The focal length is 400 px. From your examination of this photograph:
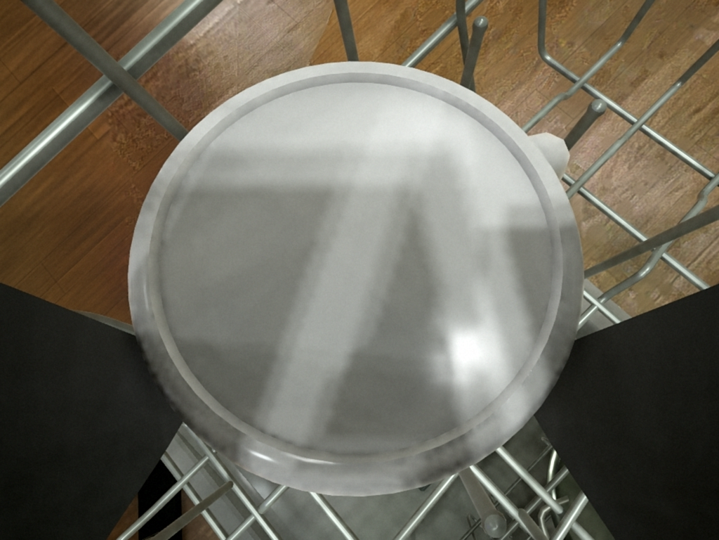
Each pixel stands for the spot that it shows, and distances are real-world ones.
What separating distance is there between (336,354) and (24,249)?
1.08 meters

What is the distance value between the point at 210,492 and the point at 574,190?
0.56m

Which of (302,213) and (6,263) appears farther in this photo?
(6,263)

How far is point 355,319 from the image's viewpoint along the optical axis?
0.06m

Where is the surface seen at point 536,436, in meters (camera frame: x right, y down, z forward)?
(0.234, 0.221, 0.531)

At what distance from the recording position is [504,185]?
71mm

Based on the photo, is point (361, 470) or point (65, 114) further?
point (65, 114)

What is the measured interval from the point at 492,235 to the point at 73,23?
7.7cm

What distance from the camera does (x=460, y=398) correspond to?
61 millimetres

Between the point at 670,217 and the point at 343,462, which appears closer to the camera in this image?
the point at 343,462

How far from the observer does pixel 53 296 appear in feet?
2.77

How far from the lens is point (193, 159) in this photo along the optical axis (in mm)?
73

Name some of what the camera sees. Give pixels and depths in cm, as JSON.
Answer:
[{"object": "dishwasher rack", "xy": [661, 242], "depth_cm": 11.5}, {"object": "white mug", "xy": [425, 311], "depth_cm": 6.5}]

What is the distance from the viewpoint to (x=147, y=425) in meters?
0.07

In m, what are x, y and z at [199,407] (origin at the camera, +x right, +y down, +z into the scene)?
(-0.024, 0.020, 0.059)

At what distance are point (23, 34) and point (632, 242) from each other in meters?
1.43

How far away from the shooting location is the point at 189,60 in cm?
90.4

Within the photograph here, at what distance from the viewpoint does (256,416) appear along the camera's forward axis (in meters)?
0.06
